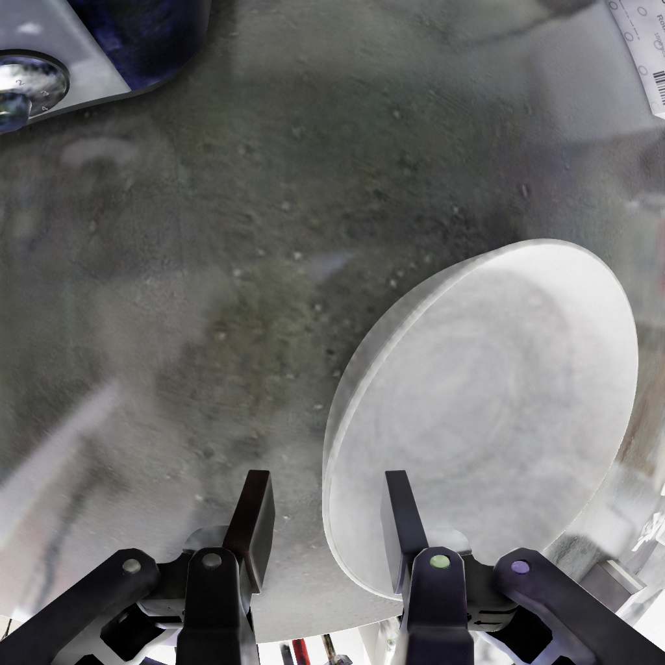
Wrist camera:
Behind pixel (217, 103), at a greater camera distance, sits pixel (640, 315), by 9.3 cm.
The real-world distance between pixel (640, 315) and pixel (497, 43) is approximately 24.9 cm.
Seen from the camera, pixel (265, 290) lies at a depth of 14.6 cm.
